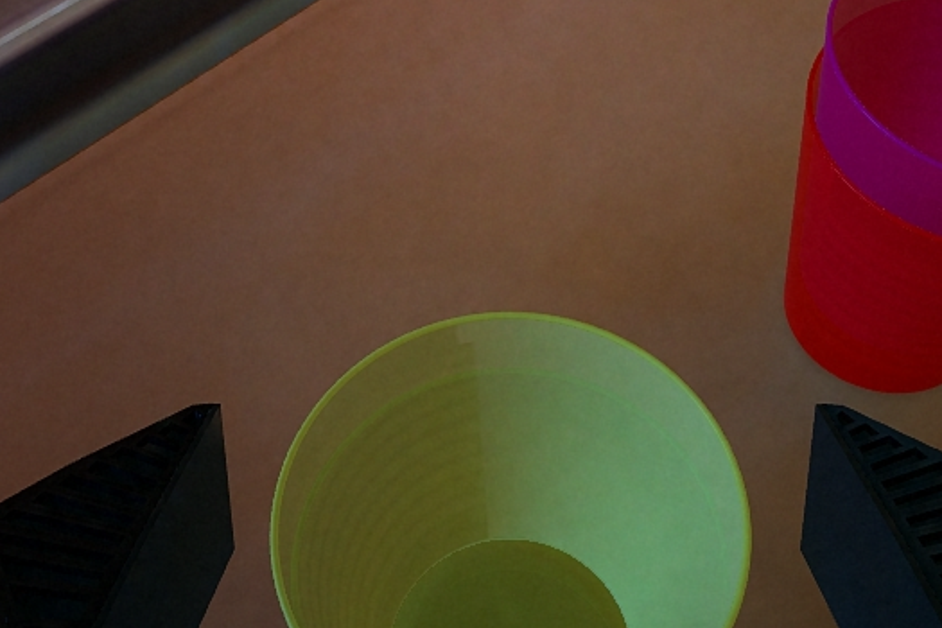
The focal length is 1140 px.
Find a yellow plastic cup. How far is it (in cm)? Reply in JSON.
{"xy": [418, 546], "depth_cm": 25.2}
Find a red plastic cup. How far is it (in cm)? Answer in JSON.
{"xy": [885, 289], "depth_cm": 26.2}
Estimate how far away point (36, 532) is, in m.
0.149
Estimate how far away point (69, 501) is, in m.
0.156
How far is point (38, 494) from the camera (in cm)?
15.7
